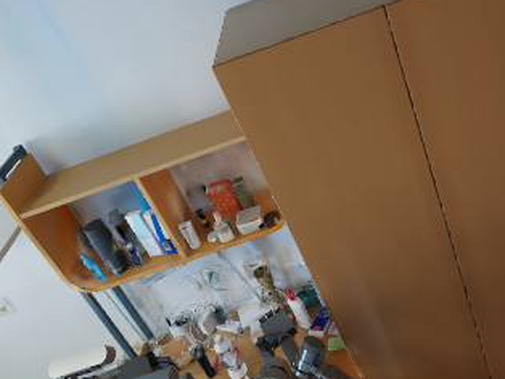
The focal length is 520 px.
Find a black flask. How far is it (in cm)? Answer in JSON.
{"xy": [102, 244], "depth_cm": 176.9}
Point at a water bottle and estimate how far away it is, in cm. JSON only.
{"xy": [238, 368], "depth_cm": 189.4}
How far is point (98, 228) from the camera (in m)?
1.75
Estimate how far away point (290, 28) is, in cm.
124.6
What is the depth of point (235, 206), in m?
1.88
